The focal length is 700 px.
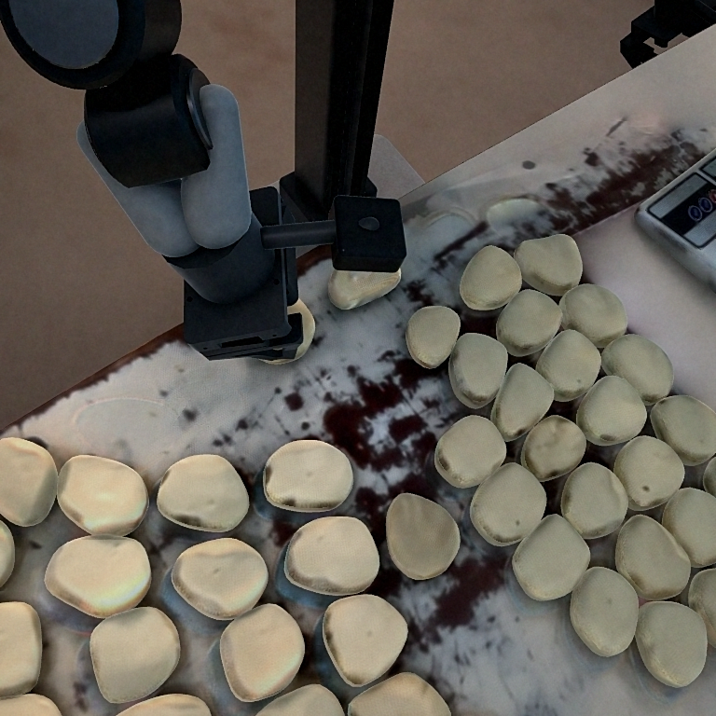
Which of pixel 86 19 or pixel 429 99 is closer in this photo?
pixel 86 19

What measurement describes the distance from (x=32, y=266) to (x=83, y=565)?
1.310 m

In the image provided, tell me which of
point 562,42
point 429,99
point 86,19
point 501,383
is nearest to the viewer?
point 86,19

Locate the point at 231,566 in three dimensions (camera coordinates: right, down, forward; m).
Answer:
(-0.080, 0.132, 0.439)

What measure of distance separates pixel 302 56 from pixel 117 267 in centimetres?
73.2

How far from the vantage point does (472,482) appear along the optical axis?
47.9 cm

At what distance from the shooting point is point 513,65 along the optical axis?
1954 mm

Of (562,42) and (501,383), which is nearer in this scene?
(501,383)

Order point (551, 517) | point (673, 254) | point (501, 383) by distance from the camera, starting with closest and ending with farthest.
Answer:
point (551, 517), point (501, 383), point (673, 254)

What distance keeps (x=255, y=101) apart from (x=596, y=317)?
1506 millimetres

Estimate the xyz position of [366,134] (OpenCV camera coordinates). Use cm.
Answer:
(1.5, -38.6, 120.0)

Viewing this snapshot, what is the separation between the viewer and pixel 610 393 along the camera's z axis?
507mm

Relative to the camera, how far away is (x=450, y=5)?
6.670 feet

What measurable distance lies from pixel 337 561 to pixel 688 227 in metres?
0.401

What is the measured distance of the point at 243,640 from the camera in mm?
418

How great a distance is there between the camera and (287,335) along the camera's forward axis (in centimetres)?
44.2

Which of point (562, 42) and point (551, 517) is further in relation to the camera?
point (562, 42)

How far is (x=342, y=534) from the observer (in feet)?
1.487

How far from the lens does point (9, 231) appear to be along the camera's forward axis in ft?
5.241

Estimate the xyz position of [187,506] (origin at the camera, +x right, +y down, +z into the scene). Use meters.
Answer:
(-0.111, 0.097, 0.453)

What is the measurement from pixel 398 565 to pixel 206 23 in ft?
6.099

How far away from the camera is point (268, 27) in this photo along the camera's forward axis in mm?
1933

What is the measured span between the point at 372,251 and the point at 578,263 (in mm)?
226
